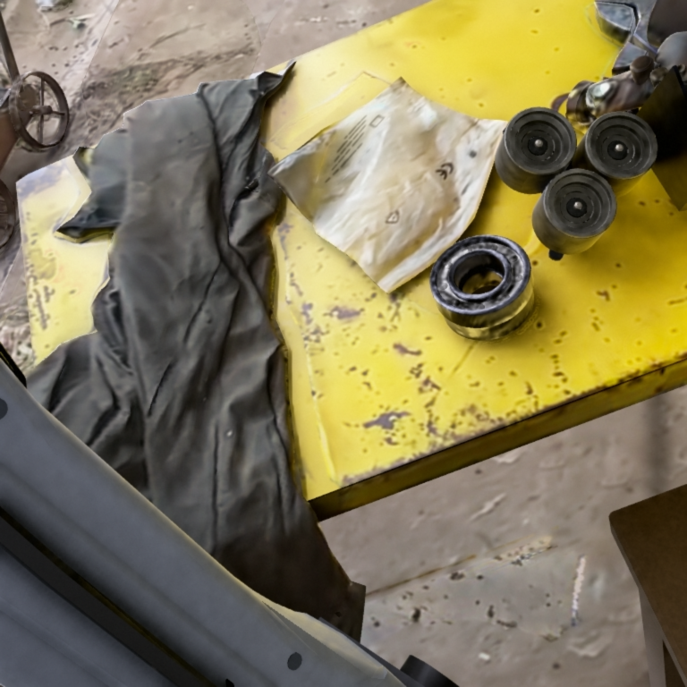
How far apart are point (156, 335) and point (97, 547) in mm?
394

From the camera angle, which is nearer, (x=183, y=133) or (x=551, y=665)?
(x=183, y=133)

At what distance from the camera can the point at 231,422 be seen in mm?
527

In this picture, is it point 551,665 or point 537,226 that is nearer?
point 537,226

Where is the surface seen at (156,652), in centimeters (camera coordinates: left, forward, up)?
(3.8, 19.5, -6.3)

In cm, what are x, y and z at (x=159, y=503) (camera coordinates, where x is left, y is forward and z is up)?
(9.8, 50.9, -8.6)

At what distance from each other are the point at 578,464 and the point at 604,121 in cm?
58.8

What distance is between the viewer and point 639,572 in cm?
52.7

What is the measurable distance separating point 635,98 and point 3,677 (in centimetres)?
46.2

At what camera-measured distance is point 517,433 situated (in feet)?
1.611

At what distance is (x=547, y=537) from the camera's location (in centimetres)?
98.6

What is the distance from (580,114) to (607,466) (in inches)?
21.09

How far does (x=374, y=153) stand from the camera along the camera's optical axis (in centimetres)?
60.5

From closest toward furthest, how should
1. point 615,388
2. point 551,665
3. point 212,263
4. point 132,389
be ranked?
1. point 615,388
2. point 132,389
3. point 212,263
4. point 551,665

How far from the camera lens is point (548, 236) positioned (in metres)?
0.501

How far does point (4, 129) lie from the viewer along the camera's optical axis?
6.724ft

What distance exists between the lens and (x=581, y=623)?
927mm
